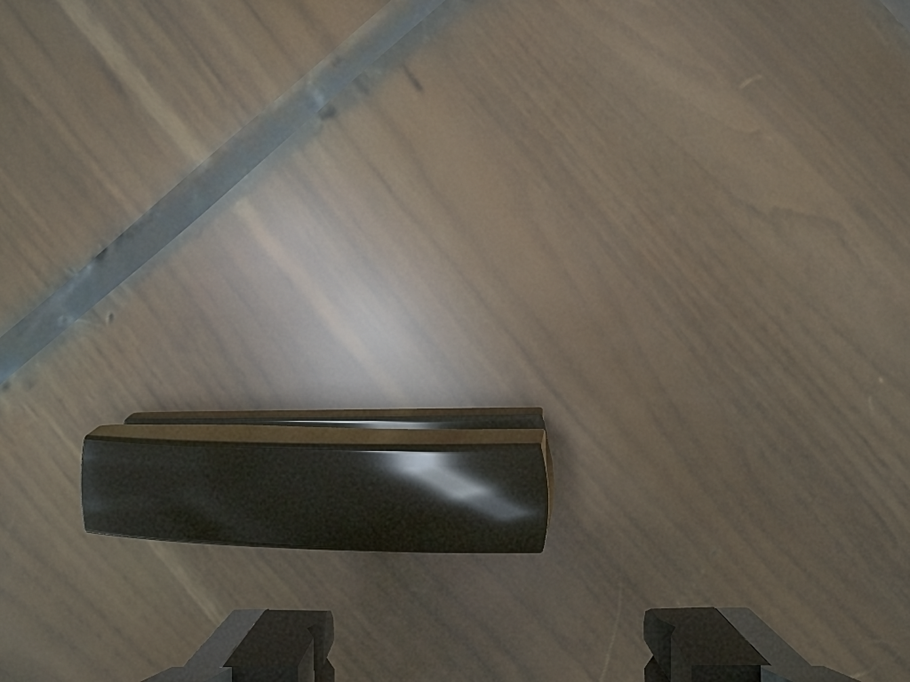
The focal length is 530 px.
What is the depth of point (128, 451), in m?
0.16
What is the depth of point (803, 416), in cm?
20.0
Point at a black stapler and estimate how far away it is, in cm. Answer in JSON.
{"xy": [224, 463], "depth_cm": 15.1}
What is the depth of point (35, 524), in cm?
20.3
